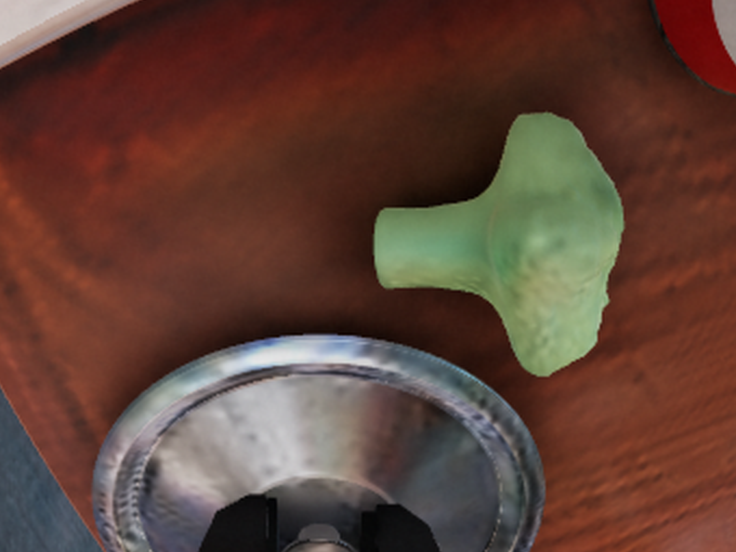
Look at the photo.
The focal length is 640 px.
larger camera distance pixel [618, 317] or the green broccoli at [544, 237]: pixel [618, 317]
nearer item, pixel [507, 174] vs pixel [295, 321]: pixel [507, 174]
depth to pixel [295, 241] (metres): 0.113
camera-to-pixel [353, 89] distance (metres): 0.104
pixel [37, 377] z distance from camera (metres): 0.120
pixel [507, 174]–the green broccoli at [544, 237] distance (metres): 0.013
